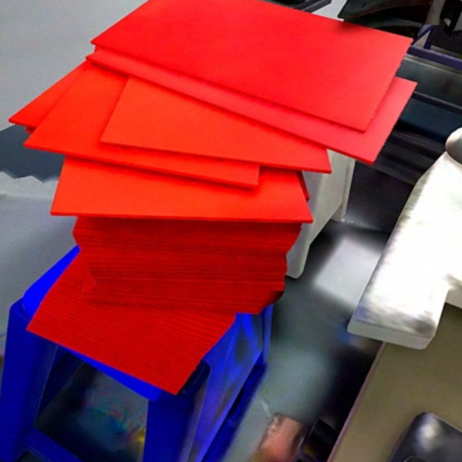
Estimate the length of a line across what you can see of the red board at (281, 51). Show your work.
True size ≈ 36.7 cm
Edges: (140, 5), (388, 86)
Size in pixels = √((388 − 140)² + (86 − 5)²) = 261 px
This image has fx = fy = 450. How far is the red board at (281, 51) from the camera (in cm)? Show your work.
Distance from the camera = focal length × true size ÷ size in pixels = 450 × 36.7 ÷ 261 = 63.3 cm
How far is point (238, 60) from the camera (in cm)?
57.1
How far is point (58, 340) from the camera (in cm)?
60.0
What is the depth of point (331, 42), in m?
0.600
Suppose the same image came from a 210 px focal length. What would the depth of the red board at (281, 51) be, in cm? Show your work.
Distance from the camera = focal length × true size ÷ size in pixels = 210 × 36.7 ÷ 261 = 29.5 cm
